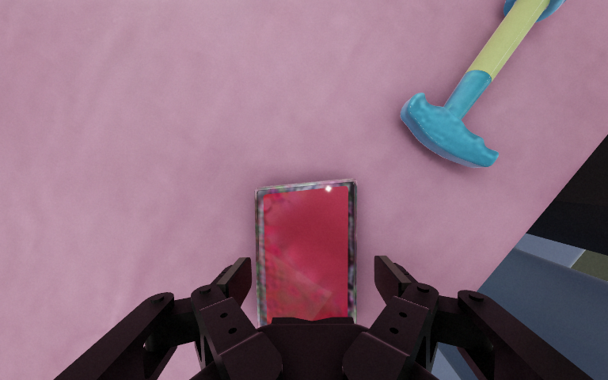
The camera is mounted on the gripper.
> which one is more distant the surface at (598, 245) or the surface at (303, 346)
The surface at (598, 245)
> Who's farther from the camera here, the surface at (121, 348) or the surface at (470, 161)?
The surface at (470, 161)
> Depth reading at the surface at (443, 312)?
Around 82mm
> Check whether the distance from the camera to the surface at (168, 337) exceeds 130mm. Answer yes or no.
No
> Could you tell me how far apart the surface at (168, 337) and the surface at (470, 161) really are?
Around 202mm
